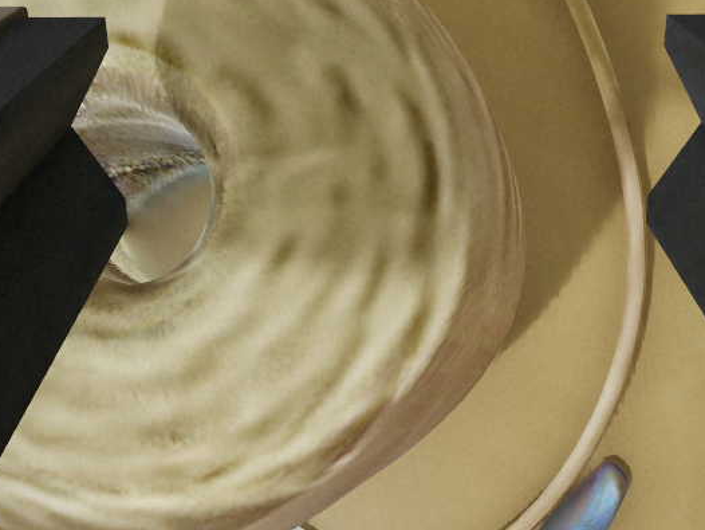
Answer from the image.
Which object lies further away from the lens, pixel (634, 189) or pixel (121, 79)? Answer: pixel (634, 189)
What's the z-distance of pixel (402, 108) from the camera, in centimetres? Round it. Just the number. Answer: 12
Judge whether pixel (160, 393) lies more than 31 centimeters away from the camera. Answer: No
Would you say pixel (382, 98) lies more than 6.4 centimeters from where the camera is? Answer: Yes
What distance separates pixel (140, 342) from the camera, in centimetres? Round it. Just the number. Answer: 12
